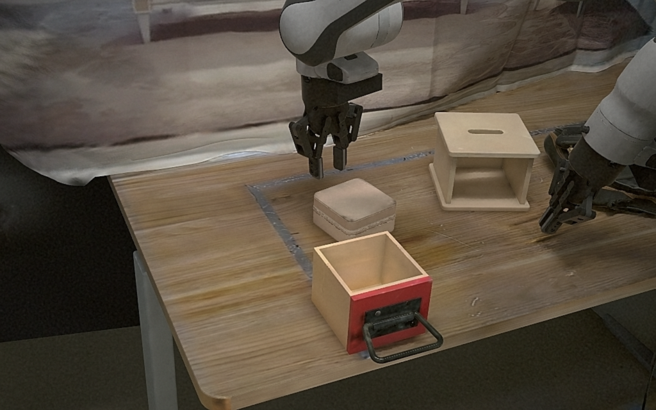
[request] Which one's nearer, the pale wooden box located at 503,154 or the point at 646,373?
[reply] the pale wooden box located at 503,154
[request] dist the wooden drawer located at 363,317 to the point at 212,3 in m?
[reply] 0.66 m
[request] 2.1 m — is the wooden drawer located at 363,317 closer than that to the camera?
[reply] yes
